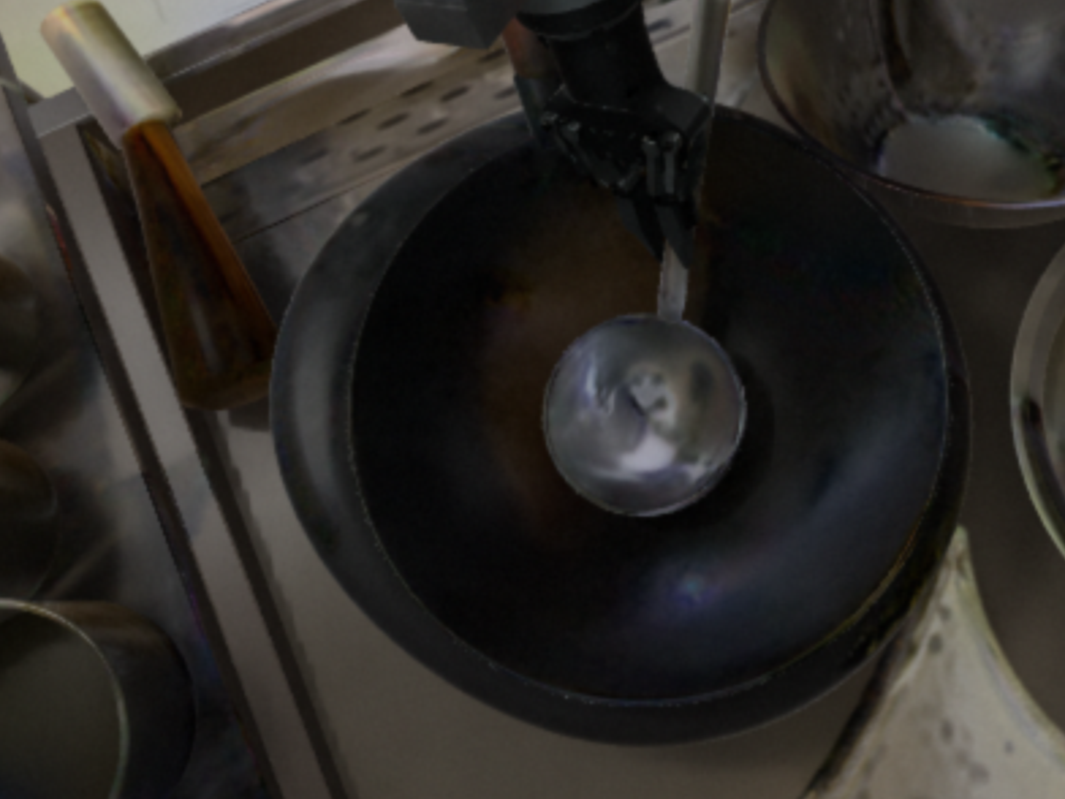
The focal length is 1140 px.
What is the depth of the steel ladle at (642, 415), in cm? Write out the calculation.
True span ≈ 12.0 cm
Edge pixels: (575, 488), (714, 339)
Span in pixels = sqrt((714 - 575)^2 + (488 - 339)^2) = 204 px
Distance = focal length * true span / span in pixels = 1140 * 12.0 / 204 = 67.1 cm
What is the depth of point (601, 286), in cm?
73.3
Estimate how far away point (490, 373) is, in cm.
71.5
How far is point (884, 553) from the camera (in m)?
0.616
